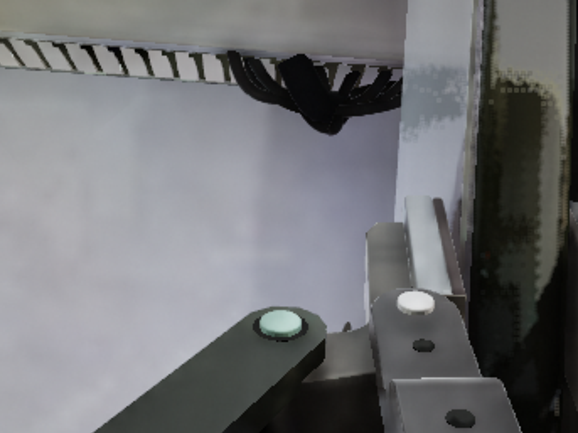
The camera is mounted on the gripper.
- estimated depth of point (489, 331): 14.4 cm.
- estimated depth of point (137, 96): 46.4 cm.
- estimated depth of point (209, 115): 46.2 cm.
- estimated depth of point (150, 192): 45.8 cm.
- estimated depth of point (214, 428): 10.2 cm.
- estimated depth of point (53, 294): 45.4 cm.
